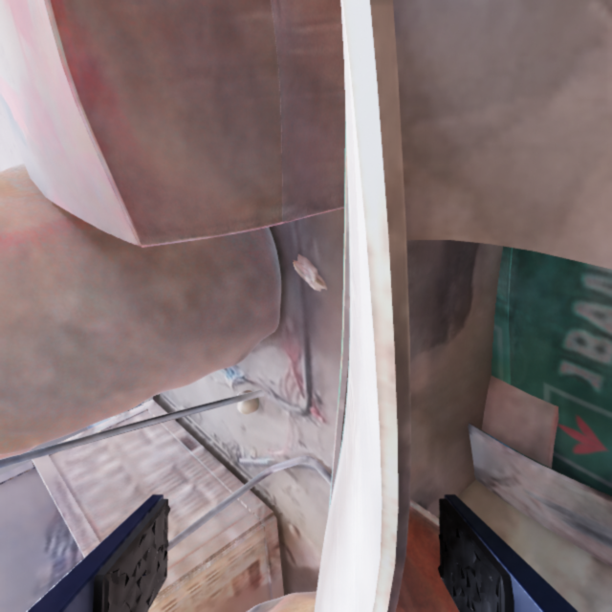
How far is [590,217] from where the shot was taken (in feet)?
0.476

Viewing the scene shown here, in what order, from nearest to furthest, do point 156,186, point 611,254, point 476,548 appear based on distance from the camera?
point 476,548 → point 611,254 → point 156,186

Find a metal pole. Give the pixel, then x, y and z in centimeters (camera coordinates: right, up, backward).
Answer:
[223,402], at (-13.2, -15.3, -75.7)

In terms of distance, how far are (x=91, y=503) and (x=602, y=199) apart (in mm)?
1024

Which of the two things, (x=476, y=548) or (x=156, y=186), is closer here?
(x=476, y=548)

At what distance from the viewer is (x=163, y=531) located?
14.8 centimetres

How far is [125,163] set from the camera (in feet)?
0.963

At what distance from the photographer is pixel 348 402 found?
24.2 cm

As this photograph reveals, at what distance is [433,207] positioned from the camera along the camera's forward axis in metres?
0.188

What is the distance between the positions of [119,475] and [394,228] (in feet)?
3.538

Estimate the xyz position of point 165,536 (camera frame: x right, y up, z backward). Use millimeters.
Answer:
(-45, -73, -151)

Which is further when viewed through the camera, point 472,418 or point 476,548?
point 472,418

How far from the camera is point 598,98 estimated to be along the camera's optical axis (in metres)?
0.126

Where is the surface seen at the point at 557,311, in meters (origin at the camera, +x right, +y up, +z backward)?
(0.163, -0.003, -0.310)

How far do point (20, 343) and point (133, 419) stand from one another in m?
0.797

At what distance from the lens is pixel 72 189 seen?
365 mm

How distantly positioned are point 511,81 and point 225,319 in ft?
1.564

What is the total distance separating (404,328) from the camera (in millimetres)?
65

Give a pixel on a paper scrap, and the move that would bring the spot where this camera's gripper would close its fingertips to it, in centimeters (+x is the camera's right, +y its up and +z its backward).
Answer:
(314, 280), offset (1.1, 10.6, -42.2)
